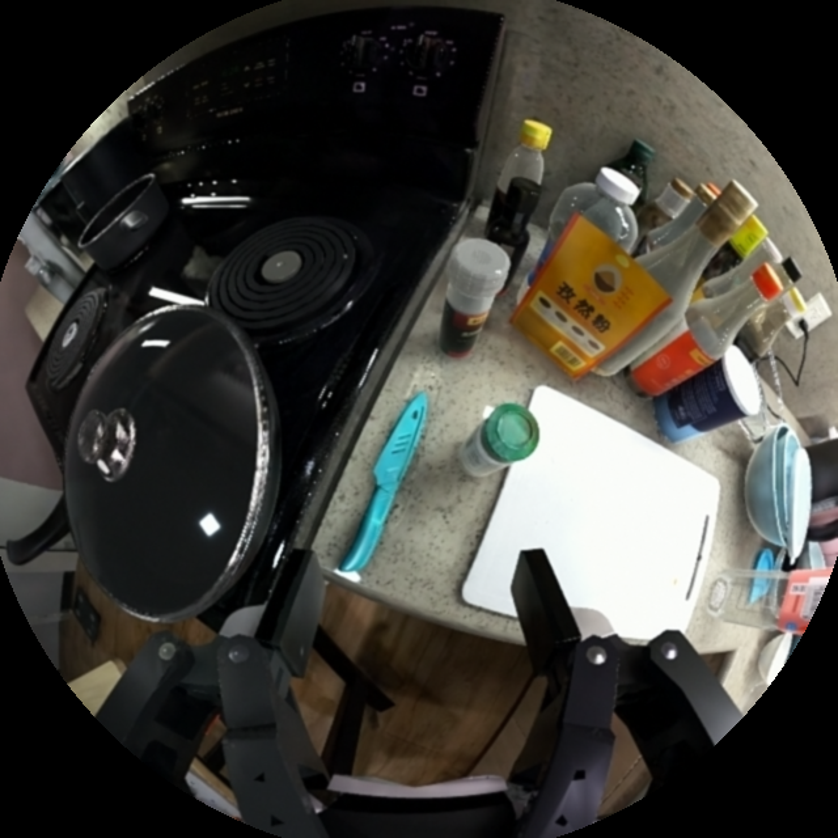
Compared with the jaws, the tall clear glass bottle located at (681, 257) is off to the right.
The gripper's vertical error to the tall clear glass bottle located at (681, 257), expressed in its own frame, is 15.8 cm up.
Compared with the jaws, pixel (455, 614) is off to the right.
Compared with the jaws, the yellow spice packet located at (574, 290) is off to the right.
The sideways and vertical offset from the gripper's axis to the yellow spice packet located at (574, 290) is 15.4 cm right and 11.7 cm up.
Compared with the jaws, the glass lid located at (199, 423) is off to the left.
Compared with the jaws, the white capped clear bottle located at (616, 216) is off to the right.
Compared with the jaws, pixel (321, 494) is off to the left.
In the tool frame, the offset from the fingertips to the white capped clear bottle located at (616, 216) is 17.2 cm right, 18.6 cm up and 15.4 cm forward.
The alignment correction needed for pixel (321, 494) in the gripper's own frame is 8.8 cm left and 6.9 cm down.
